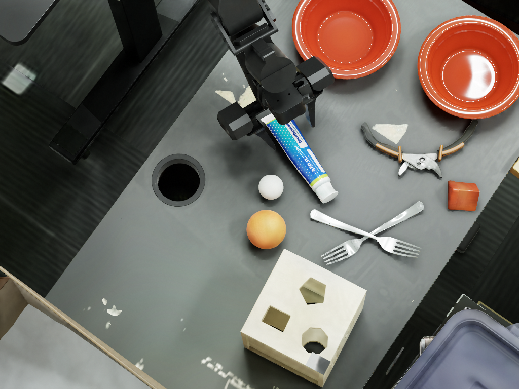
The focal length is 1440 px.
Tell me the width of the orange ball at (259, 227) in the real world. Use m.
0.06 m.

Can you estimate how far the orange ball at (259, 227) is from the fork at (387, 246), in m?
0.21 m.

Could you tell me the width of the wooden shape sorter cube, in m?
0.15 m.

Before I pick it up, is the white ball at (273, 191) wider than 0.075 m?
No.

